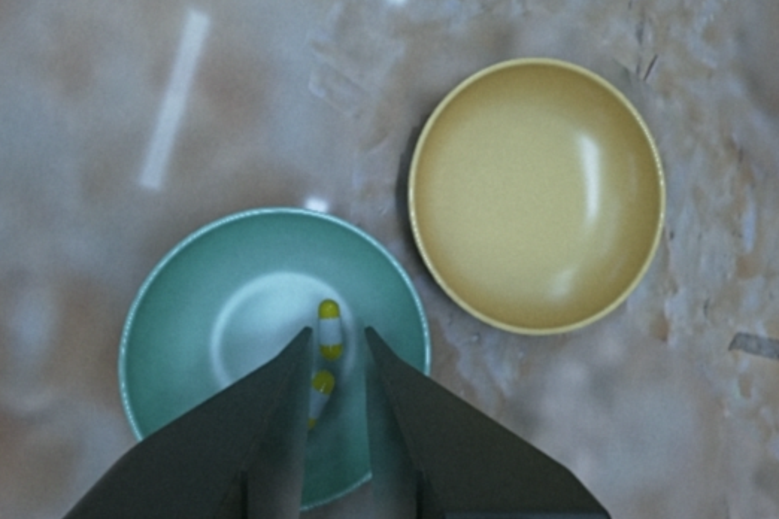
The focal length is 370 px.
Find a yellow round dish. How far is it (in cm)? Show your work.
Location: (514, 152)
Edges: (536, 58), (536, 335)
Size in the image = 335 - 58 = 277 px
Real size ≈ 9.9 cm
Distance = focal length × real size / size in the image = 370 × 9.9 / 277 = 13.2 cm
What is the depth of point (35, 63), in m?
0.127
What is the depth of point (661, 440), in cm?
15.7
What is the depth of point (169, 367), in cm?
12.4
